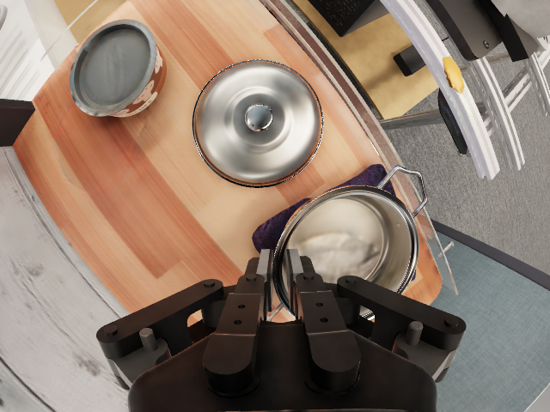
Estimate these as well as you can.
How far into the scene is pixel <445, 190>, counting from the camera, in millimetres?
765
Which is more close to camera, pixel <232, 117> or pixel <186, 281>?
pixel <232, 117>
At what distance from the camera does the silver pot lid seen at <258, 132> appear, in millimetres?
156
